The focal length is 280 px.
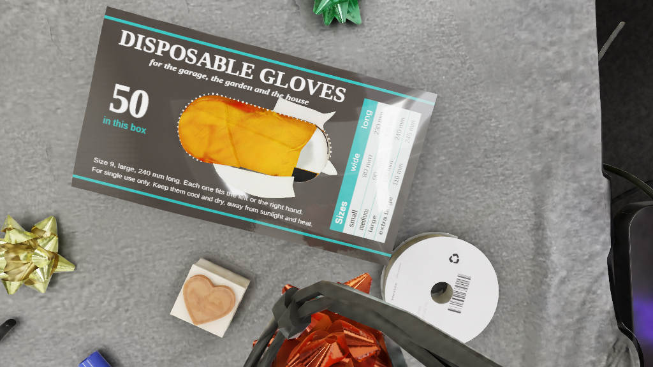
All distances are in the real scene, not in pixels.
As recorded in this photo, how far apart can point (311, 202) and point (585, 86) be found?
26.7 centimetres

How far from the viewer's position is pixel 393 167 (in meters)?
0.205

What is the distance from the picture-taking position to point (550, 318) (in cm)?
27.3

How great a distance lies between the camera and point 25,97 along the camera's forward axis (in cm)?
25.6

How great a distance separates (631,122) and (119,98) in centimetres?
142.0

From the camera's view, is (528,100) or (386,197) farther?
(528,100)

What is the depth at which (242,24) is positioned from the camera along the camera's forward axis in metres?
0.251

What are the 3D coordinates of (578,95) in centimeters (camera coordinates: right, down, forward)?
(22.7, -8.0, 25.6)

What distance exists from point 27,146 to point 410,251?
35.9 centimetres

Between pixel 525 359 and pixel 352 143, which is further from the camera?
pixel 525 359

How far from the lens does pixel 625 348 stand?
0.273 metres

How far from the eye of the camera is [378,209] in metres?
0.208

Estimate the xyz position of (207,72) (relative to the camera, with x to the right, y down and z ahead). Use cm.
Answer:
(-8.4, -7.8, 20.0)

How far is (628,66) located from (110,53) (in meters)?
1.420

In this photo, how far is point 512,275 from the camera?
0.269m

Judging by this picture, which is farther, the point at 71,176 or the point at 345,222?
the point at 71,176

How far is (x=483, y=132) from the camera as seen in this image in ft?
0.850
